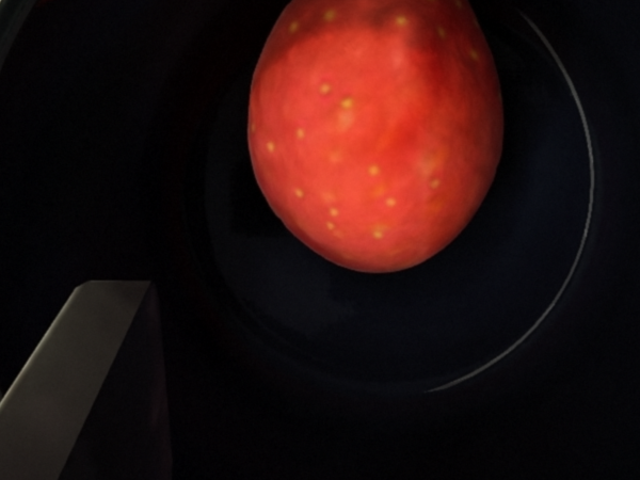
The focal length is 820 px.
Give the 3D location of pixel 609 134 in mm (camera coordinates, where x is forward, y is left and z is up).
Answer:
(174, -62, 22)

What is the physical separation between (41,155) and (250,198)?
0.219 ft

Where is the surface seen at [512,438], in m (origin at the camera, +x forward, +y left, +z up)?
(0.165, -0.039, -0.040)

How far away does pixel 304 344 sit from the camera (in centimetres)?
18.9

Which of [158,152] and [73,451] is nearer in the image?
[73,451]

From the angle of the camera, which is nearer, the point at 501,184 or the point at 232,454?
the point at 232,454

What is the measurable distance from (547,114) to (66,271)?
10.6 centimetres

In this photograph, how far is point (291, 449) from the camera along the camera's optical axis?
0.167 meters

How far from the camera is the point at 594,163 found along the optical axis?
6.97 inches

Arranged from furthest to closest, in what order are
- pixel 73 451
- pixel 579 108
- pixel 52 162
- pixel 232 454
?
pixel 579 108
pixel 232 454
pixel 52 162
pixel 73 451

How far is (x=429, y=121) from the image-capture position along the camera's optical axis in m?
0.130

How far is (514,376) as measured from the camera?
18.2cm

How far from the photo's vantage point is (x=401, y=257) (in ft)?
0.484

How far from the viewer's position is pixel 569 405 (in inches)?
6.36

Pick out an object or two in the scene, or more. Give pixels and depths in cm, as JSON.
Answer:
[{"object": "red fruit", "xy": [401, 112], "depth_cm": 12.9}]

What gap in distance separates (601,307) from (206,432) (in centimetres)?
8.7

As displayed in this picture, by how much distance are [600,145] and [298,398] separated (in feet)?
0.285

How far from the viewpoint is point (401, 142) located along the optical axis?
0.129 m
